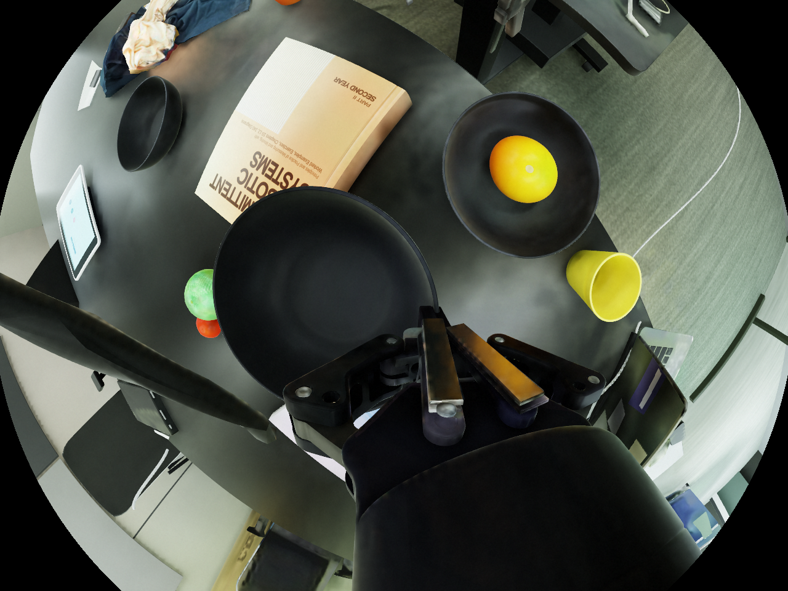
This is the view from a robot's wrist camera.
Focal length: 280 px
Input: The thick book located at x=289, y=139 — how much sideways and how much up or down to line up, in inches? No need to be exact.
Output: Go 5 inches left and 6 inches up.
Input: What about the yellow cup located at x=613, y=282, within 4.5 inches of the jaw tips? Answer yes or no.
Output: No.
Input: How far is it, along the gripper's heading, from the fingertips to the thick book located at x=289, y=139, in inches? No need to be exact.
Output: It's 6 inches.
